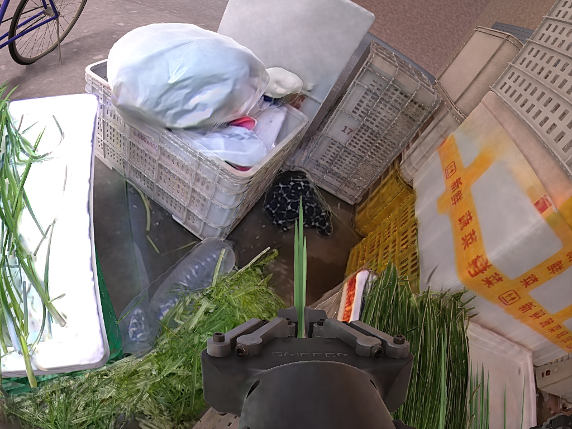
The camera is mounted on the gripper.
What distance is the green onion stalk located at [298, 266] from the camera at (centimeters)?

24.5 centimeters

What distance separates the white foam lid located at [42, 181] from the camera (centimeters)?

29.6 centimeters

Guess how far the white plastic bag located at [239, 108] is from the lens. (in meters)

0.621 meters

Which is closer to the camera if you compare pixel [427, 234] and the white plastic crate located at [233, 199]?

Pixel [427, 234]

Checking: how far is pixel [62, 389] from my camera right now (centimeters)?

39.5 centimeters

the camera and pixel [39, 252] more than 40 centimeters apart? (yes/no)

No

